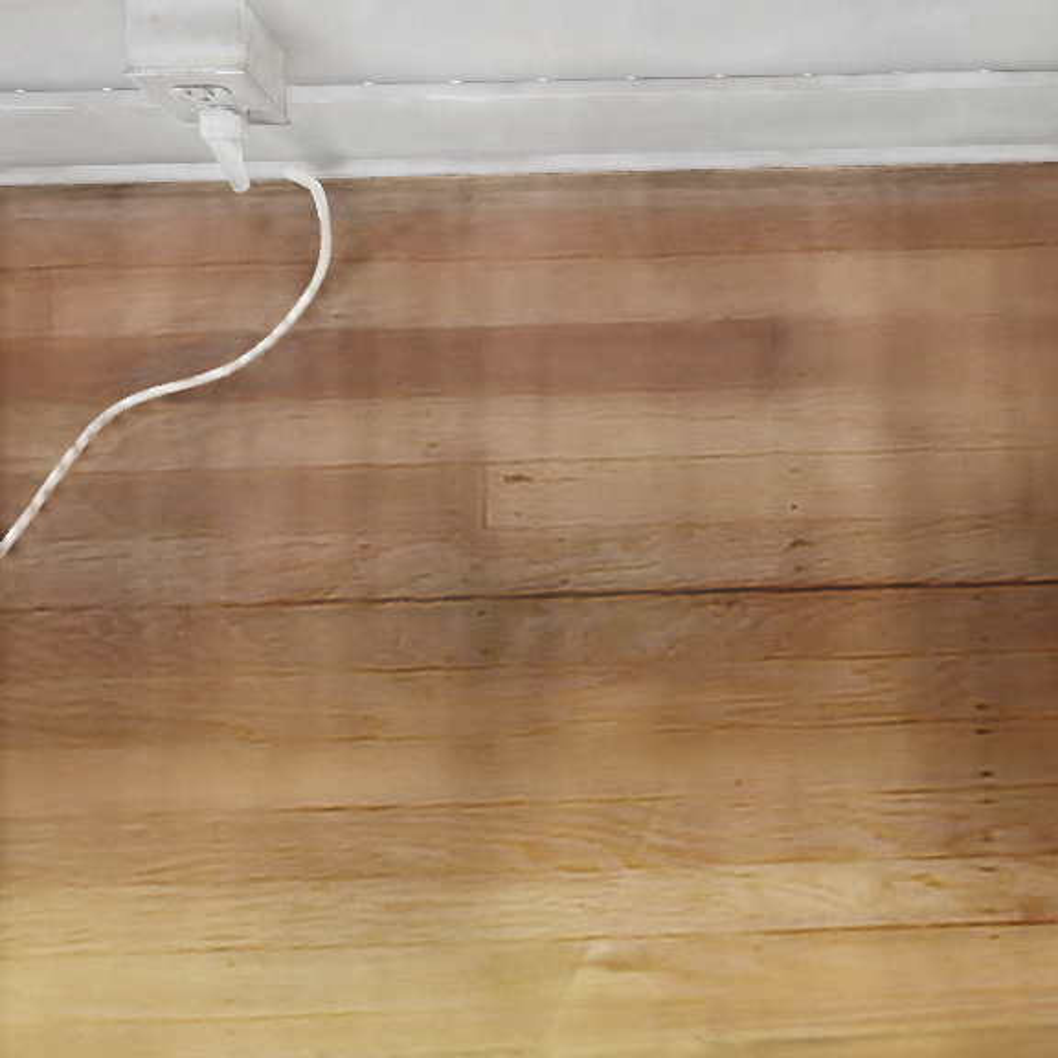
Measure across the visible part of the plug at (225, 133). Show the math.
True span ≈ 3.9 cm
Endpoints: (225, 110), (225, 175)
Span in the image = 175 - 110 = 65 px
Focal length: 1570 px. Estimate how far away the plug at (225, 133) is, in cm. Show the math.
Depth = focal length * true span / span in the image = 1570 * 3.9 / 65 = 94.2 cm
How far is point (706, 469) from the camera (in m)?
1.217
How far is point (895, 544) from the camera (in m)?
1.220
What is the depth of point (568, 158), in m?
1.200
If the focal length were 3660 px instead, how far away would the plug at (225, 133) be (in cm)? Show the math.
Depth = focal length * true span / span in the image = 3660 * 3.9 / 65 = 219.6 cm
